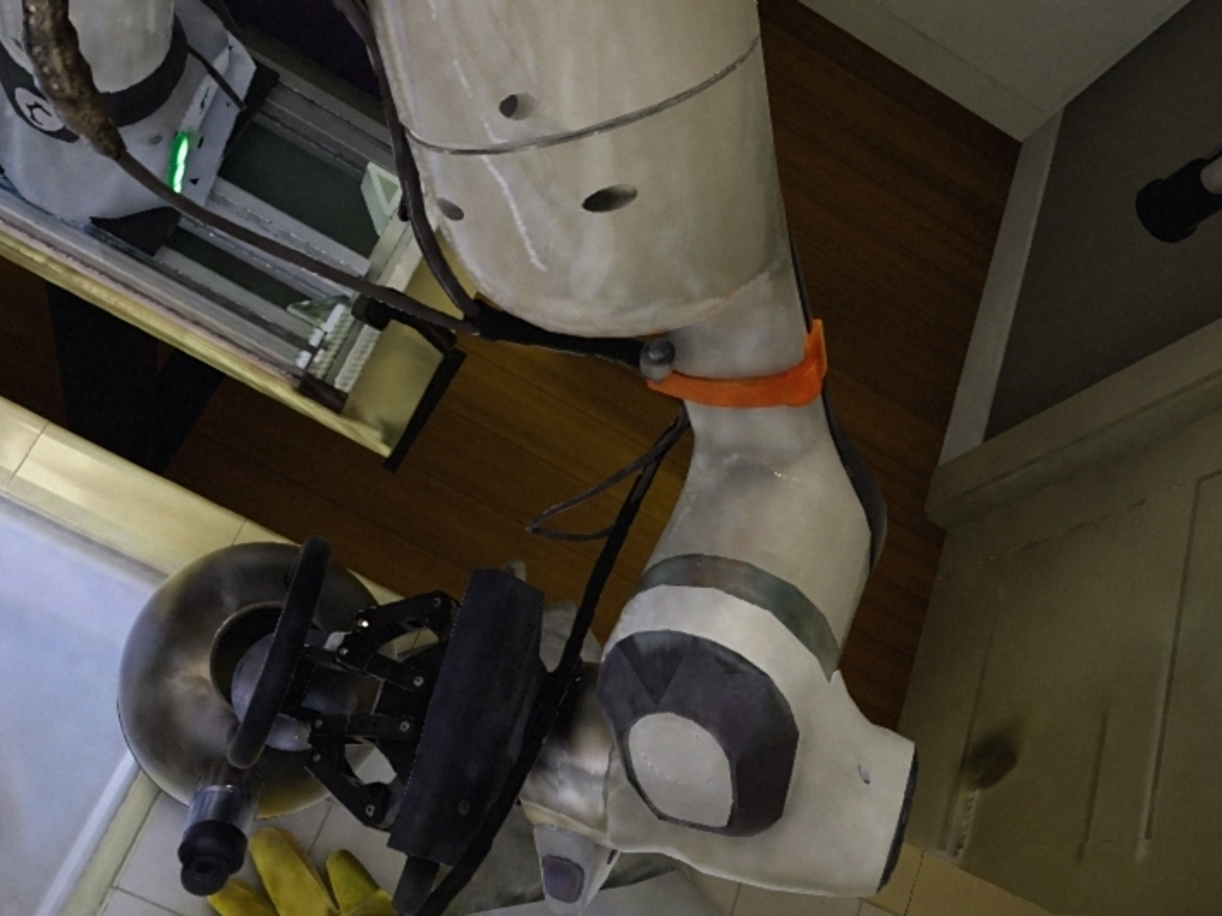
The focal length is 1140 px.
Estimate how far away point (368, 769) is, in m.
0.85
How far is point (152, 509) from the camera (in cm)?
84.9
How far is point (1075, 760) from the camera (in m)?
1.64
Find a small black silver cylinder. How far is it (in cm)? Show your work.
Pixel: (217, 817)
Endpoints: (199, 896), (229, 785)
Apparent size = sqrt((229 - 199)^2 + (896 - 785)^2) = 115 px
Physical size: about 6.7 cm
Distance from the camera = focal length * physical size / apparent size = 1140 * 6.7 / 115 = 66.4 cm
